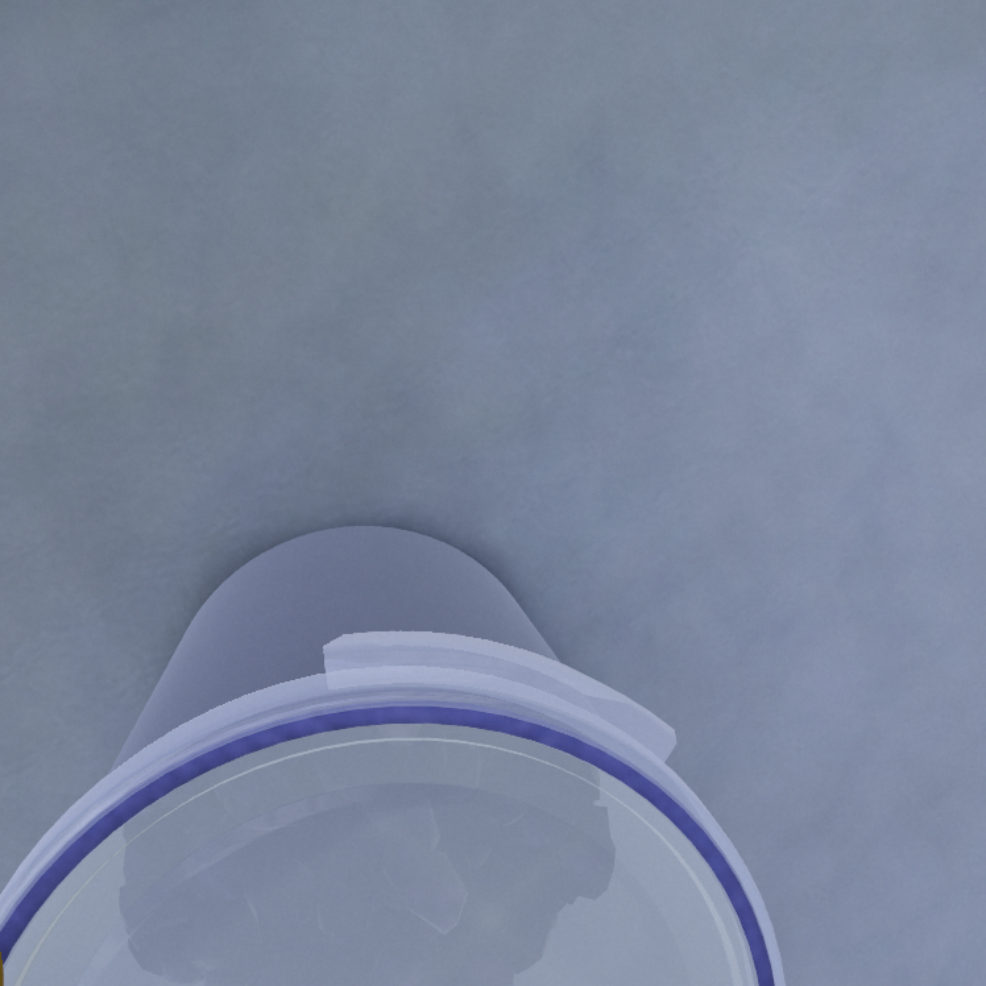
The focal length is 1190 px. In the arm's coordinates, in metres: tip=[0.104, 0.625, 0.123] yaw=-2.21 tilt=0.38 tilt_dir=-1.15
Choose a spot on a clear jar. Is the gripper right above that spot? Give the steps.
Clear jar: pixel (459, 650)
Going straight down, the gripper lands at: (520, 685)
Error right in the image: about -0.007 m
Error up in the image: about 0.004 m
Image right, in the arm's axes = (cos(yaw), sin(yaw)) = (cos(-2.21), sin(-2.21)) = (-0.597, -0.803)
Image up, in the arm's axes = (-sin(yaw), cos(yaw)) = (0.803, -0.597)
Move = error right * image right + error up * image up = -0.007 * (-0.597, -0.803) + 0.004 * (0.803, -0.597) = (0.007, 0.003) m
Goal = tip + move = (0.104, 0.625) + (0.007, 0.003) = (0.111, 0.628) m
Length of the move = sqrt(0.007^2 + 0.003^2) = 0.008 m
Lined up (within 0.02 m)? 0.008 < 0.02, so yes
